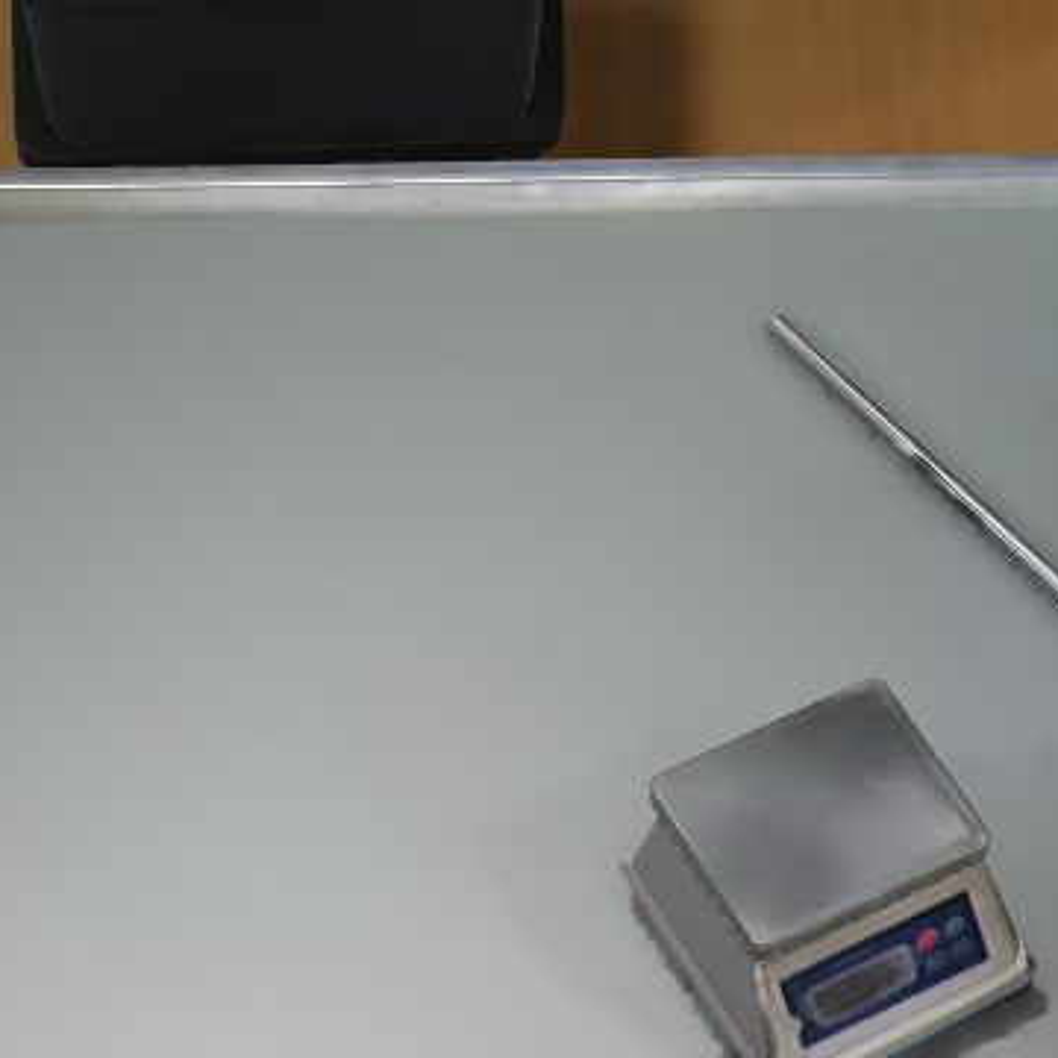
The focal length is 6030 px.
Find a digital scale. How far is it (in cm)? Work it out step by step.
Pixel: (847, 909)
Edge pixels: (682, 960), (978, 818)
Size in pixels = √((978 − 682)² + (960 − 818)²) = 328 px
Physical size ≈ 24.9 cm
Distance from the camera = focal length × physical size ÷ size in pixels = 6030 × 24.9 ÷ 328 = 457.8 cm
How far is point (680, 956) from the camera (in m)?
4.516
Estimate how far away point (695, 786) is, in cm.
447.2
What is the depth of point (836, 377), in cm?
486.0
